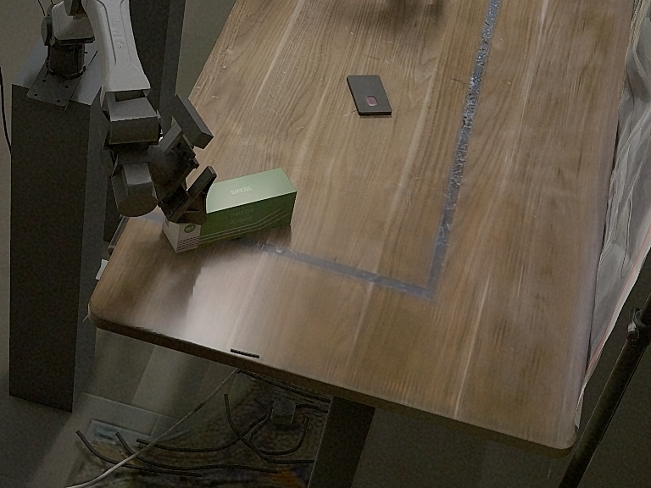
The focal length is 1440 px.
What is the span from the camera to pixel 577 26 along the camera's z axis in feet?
9.231

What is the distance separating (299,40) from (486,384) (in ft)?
2.689

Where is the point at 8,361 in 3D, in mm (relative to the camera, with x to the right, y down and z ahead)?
(-685, 254, 3112)

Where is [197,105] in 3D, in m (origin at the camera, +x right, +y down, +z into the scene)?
(-0.219, -0.238, 2.470)

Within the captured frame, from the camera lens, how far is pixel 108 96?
1984 mm

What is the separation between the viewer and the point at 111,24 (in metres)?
2.027

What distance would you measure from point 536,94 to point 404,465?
0.901m

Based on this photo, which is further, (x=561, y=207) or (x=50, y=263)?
(x=50, y=263)

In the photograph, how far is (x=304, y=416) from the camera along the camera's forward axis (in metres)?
3.139

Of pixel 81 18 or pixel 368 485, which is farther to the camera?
pixel 368 485

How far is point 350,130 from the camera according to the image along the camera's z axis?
248.9 centimetres

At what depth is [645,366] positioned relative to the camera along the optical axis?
340.5 centimetres

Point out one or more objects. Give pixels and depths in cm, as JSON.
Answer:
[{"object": "black card holder", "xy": [364, 90], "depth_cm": 255.7}]

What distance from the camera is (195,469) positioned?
297.1cm

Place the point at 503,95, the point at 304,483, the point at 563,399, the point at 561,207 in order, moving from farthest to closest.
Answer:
the point at 304,483 → the point at 503,95 → the point at 561,207 → the point at 563,399

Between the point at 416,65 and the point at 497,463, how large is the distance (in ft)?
3.173

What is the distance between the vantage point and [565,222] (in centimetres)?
241.7

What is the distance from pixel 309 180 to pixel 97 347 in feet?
3.224
